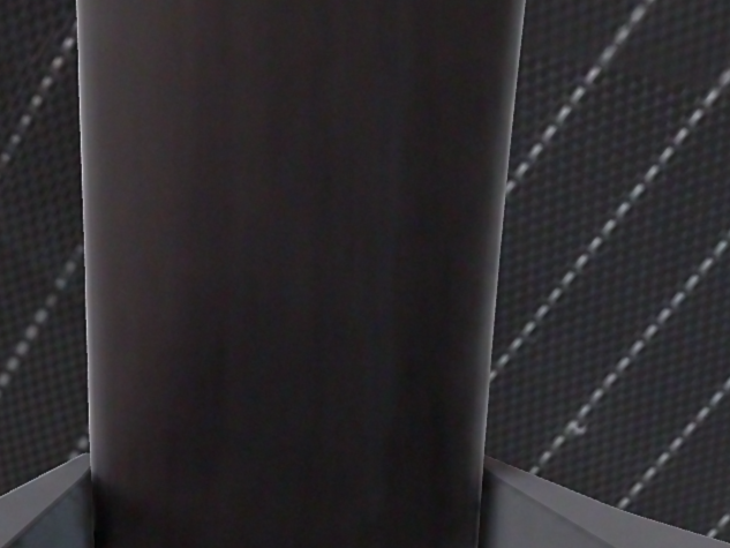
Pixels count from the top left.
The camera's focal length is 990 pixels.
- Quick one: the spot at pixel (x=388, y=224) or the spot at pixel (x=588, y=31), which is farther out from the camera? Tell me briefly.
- The more distant is the spot at pixel (x=588, y=31).
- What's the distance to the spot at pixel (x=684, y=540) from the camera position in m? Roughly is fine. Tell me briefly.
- 0.08 meters, roughly.
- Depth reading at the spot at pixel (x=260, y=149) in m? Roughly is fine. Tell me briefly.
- Its depth is about 0.09 meters.
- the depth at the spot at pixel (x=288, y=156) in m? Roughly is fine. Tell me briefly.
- Depth: 0.09 meters.
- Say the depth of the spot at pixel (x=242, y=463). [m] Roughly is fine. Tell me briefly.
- Somewhere near 0.10 meters.
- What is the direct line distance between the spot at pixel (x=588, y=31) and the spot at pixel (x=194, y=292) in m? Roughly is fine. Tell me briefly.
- That's roughly 0.11 meters.
